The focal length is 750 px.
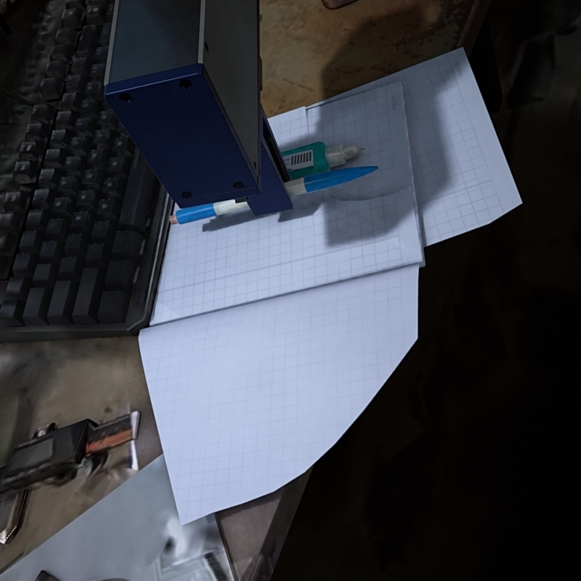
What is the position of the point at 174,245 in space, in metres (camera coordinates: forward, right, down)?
(0.546, -0.085, -0.033)

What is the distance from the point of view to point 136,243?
542mm

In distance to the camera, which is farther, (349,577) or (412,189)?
(349,577)

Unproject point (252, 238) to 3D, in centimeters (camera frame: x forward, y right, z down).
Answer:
(51.9, -2.7, -3.6)

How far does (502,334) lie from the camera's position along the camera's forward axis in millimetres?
1234

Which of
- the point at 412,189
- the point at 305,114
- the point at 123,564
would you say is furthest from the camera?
the point at 305,114

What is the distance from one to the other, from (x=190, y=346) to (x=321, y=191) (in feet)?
0.45

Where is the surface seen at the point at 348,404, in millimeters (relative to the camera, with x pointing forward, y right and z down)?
(415, 32, 63)

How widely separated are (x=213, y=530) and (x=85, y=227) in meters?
0.25

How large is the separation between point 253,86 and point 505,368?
0.92m

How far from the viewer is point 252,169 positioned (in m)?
0.36

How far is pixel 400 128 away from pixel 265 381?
0.659 feet

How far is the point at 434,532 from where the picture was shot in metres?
1.13

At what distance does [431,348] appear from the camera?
1267 millimetres

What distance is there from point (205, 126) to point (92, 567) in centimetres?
28.0

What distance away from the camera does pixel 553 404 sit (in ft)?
3.78

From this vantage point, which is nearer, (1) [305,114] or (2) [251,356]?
(2) [251,356]

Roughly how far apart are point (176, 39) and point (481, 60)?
3.703 ft

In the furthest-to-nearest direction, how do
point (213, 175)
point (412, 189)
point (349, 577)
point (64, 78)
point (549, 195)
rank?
1. point (549, 195)
2. point (349, 577)
3. point (64, 78)
4. point (412, 189)
5. point (213, 175)

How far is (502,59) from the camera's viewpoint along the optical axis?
1.50 meters

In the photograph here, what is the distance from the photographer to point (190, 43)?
0.31 metres

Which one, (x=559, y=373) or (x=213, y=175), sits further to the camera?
(x=559, y=373)

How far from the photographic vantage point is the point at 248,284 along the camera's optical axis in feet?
1.65
